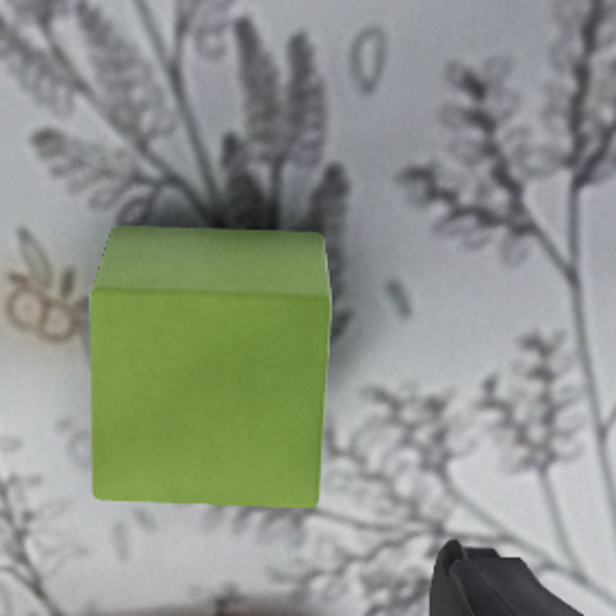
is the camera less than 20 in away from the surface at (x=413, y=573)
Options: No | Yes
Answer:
Yes
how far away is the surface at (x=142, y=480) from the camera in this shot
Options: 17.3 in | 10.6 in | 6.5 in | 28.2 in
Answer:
6.5 in
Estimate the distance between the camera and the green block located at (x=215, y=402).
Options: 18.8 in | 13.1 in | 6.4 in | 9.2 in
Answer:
6.4 in
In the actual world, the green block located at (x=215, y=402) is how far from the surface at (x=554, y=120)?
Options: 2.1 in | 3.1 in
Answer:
2.1 in
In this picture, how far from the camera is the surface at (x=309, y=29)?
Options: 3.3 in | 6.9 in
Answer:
6.9 in
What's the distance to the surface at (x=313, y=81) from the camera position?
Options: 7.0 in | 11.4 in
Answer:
7.0 in
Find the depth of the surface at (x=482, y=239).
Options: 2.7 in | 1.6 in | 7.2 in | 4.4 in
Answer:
7.2 in
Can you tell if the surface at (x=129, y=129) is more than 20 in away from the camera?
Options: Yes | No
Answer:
No
